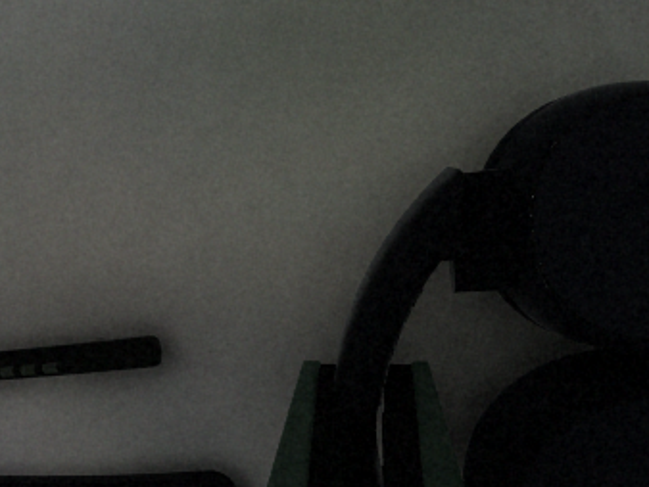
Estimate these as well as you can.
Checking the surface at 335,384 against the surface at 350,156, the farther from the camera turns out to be the surface at 350,156.
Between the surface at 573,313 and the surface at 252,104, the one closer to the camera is the surface at 573,313.
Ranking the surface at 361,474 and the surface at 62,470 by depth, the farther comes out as the surface at 62,470.
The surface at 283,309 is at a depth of 18.0 cm.
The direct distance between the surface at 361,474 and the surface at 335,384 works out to 2.5 cm.
